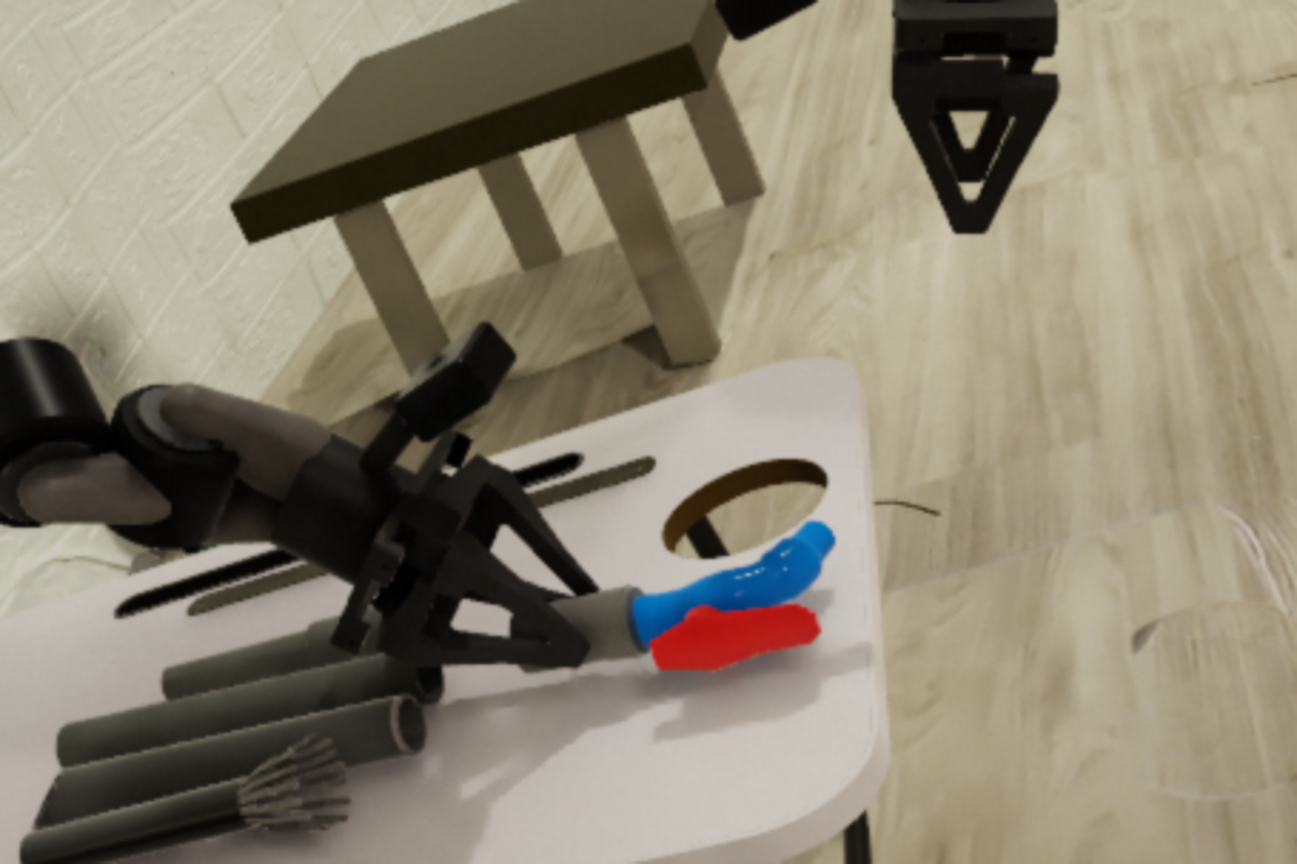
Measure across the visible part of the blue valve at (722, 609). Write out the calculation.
Physical span ≈ 10.2 cm
Opposite edges: (590, 651), (815, 580)
Span in pixels = √((815 - 590)² + (651 - 580)²) = 236 px
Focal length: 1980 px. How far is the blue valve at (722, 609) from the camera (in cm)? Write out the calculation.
Distance from the camera = focal length × physical span / span in pixels = 1980 × 10.2 / 236 = 85.6 cm
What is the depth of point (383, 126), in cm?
190.5
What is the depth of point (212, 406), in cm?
83.4
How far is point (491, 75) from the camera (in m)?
1.914
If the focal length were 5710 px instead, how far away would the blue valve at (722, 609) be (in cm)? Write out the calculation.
Distance from the camera = focal length × physical span / span in pixels = 5710 × 10.2 / 236 = 246.8 cm
